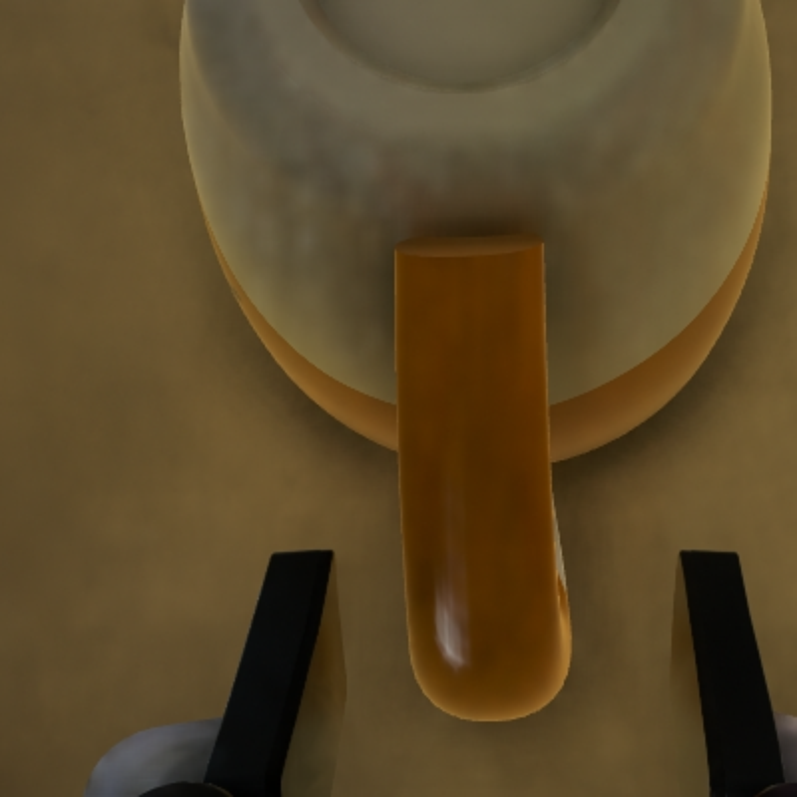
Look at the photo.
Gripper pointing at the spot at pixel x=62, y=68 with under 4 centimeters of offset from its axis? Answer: no
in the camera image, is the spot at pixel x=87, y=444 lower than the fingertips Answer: no
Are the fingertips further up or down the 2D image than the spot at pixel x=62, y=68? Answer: down
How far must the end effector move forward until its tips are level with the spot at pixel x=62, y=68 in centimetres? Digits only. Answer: 10.9
